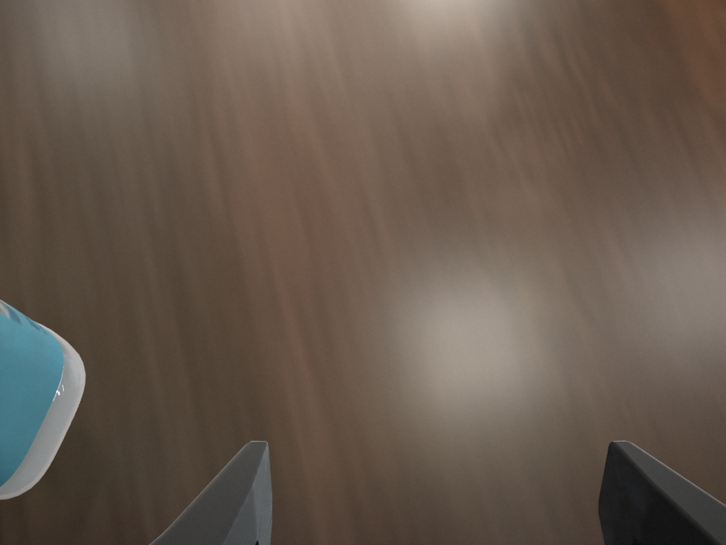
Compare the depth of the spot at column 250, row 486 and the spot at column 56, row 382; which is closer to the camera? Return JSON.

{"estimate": "spot at column 250, row 486"}

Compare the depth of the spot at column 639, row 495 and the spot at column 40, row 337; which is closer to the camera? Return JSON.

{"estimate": "spot at column 639, row 495"}

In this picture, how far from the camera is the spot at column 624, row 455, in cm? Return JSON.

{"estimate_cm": 11}

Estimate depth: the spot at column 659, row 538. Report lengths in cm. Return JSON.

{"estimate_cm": 10}

